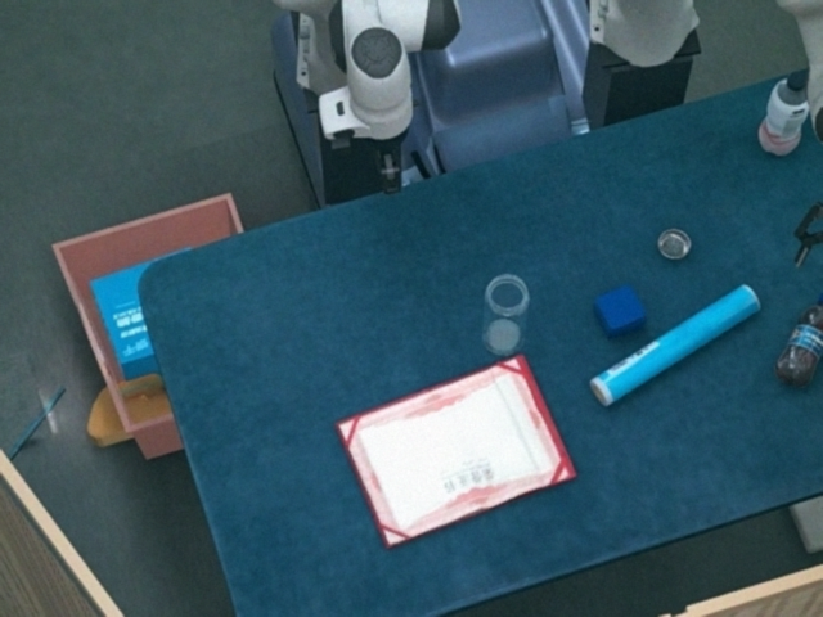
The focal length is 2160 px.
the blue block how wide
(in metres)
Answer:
0.08 m wide.
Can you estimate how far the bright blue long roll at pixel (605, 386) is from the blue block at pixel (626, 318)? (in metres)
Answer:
About 0.12 m, straight-line.
